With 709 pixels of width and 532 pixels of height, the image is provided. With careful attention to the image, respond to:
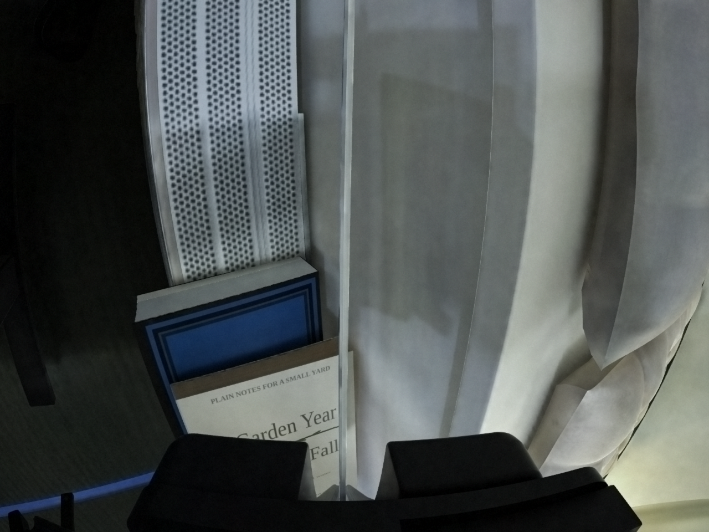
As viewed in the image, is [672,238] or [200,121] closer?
[672,238]

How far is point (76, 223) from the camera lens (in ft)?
1.995

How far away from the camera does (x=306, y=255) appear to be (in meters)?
0.315

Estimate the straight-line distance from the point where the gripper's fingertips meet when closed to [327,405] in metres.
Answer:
0.150

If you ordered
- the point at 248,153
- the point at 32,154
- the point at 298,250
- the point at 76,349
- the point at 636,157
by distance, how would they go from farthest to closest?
the point at 76,349 → the point at 32,154 → the point at 298,250 → the point at 248,153 → the point at 636,157

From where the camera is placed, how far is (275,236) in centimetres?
29.2

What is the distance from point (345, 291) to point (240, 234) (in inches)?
8.34

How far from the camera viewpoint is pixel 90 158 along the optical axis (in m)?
0.585

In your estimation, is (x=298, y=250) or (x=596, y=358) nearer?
(x=596, y=358)

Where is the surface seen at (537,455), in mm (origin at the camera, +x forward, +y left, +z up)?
(208, -126, -131)

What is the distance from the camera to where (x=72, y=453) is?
719mm

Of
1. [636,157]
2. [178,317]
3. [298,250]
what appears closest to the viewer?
[636,157]

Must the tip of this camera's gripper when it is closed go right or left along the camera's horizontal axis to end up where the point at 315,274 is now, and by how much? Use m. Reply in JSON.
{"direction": "left", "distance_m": 0.024}

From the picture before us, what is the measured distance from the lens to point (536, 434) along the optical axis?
21.9cm

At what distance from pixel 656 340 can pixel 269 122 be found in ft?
1.098

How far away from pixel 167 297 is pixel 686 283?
313mm

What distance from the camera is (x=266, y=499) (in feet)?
0.111

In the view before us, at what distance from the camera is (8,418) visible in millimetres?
590

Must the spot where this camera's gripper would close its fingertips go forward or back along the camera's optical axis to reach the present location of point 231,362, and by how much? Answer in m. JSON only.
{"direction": "forward", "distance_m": 0.120}

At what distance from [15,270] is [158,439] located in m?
0.627

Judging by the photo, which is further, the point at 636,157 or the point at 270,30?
the point at 270,30

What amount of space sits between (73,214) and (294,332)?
0.641 meters

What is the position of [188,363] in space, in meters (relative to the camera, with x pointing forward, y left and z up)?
(0.235, 0.118, -0.069)

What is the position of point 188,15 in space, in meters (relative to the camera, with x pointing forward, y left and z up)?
(0.193, 0.114, 0.173)

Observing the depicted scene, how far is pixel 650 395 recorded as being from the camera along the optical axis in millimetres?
202

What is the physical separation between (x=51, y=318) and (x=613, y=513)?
934 mm

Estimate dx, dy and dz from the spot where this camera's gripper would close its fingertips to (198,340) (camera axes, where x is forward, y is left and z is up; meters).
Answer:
(0.099, 0.102, 0.045)
